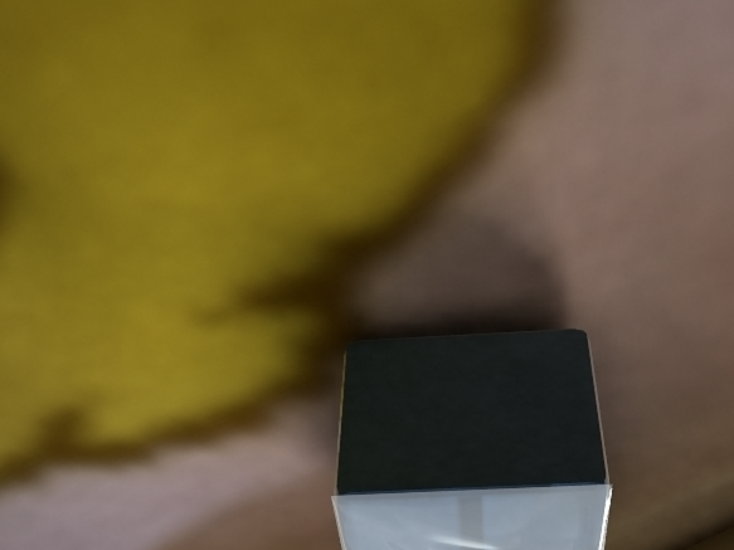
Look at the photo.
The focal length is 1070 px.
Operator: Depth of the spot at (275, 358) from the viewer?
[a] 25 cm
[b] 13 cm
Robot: b
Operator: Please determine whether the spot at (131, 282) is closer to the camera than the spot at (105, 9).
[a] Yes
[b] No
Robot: b
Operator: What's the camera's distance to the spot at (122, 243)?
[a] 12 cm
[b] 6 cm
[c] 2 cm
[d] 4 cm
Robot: a
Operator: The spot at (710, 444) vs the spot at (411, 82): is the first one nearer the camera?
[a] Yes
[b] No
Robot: b
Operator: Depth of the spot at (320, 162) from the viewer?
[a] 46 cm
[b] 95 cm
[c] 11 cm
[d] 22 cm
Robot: c
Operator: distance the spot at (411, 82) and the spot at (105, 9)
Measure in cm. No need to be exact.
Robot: 3 cm
